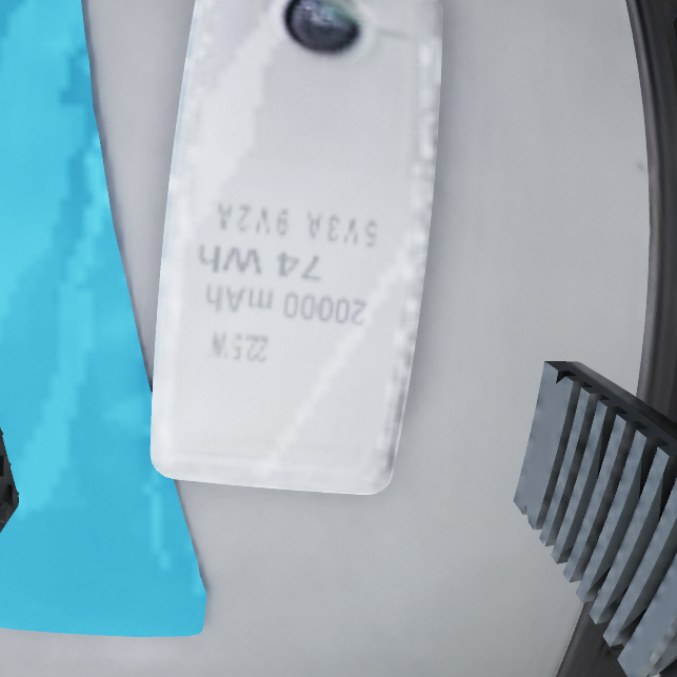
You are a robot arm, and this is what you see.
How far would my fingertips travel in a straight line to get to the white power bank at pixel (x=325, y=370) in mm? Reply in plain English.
Right now, the white power bank at pixel (x=325, y=370) is 60 millimetres from the gripper tips.
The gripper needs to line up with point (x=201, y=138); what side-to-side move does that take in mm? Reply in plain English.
For the fingers to line up with point (x=201, y=138), the hand should shift 16 millimetres to the left.
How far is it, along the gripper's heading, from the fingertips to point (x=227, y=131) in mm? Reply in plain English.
In the pointing direction, the distance still to close between the jaws and point (x=227, y=131) is 67 millimetres.
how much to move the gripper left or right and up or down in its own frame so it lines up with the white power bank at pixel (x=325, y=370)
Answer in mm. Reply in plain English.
Aligning the claw with the white power bank at pixel (x=325, y=370) in gripper coordinates takes 15 millimetres to the right and 11 millimetres down.
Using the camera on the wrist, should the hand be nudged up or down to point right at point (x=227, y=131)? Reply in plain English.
Pointing the TCP at point (x=227, y=131) means moving it in the image up.
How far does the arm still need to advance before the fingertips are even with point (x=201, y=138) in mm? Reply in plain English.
Along the tool axis, point (x=201, y=138) sits beyond the tool tip by 67 millimetres.
